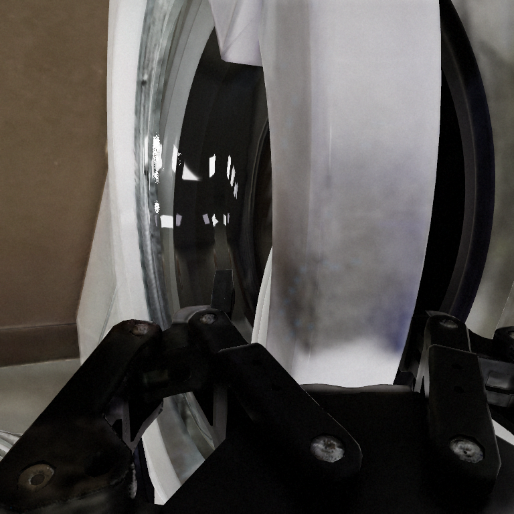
* **fingertip proximity winner the point at (467,264) vs the point at (124,4):** the point at (467,264)
* **the point at (493,202) from fingertips, gripper axes:** right 8.8 centimetres; up 3.1 centimetres; forward 1.9 centimetres
